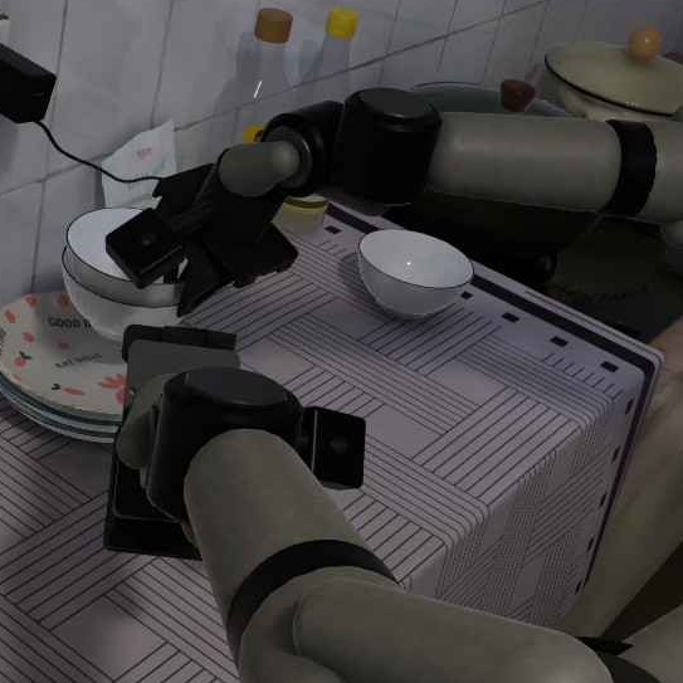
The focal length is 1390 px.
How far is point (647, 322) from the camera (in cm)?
161.4
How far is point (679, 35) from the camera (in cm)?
254.1
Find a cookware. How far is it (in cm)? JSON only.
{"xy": [618, 74], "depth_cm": 185.3}
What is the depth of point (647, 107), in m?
1.810
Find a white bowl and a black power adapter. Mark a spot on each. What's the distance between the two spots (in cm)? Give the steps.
White bowl: at (401, 289), depth: about 132.8 cm
Black power adapter: at (14, 72), depth: about 103.0 cm
Gap across the image: about 37.3 cm
Depth gap = 132.8 - 103.0 = 29.8 cm
Straight-line distance = sqrt(gap across the image^2 + depth gap^2) = sqrt(37.3^2 + 29.8^2) = 47.7 cm
